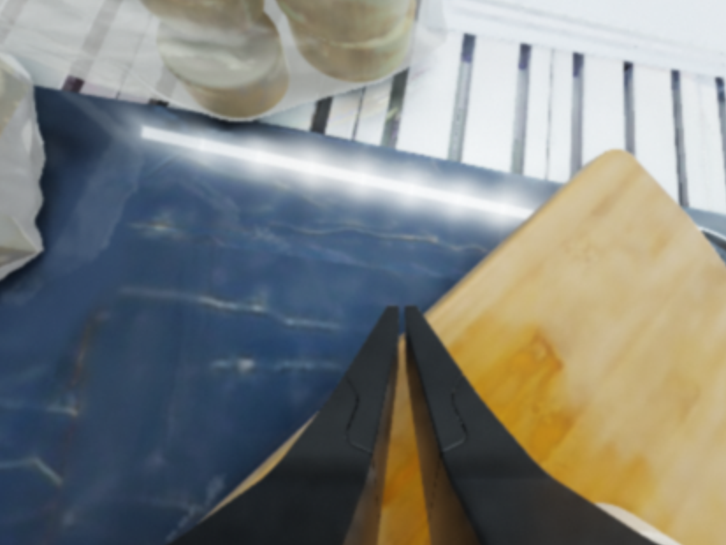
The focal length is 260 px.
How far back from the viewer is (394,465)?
0.357ft

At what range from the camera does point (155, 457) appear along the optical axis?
128mm

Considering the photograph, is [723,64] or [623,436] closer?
[623,436]

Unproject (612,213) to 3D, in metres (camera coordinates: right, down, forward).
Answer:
(0.135, -0.032, 0.119)

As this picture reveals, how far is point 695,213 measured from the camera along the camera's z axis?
5.44 inches

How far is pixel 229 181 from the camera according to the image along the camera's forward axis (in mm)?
141

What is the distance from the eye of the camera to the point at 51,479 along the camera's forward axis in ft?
0.420

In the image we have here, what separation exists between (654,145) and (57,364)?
348 millimetres

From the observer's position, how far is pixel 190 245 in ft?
0.450

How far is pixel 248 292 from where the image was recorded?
0.442 ft

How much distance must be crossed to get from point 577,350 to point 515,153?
0.410ft

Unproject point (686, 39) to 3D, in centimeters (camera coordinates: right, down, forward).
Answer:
(24.3, -17.4, 14.9)

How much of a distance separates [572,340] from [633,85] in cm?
19.4

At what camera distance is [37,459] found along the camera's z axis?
0.422 ft
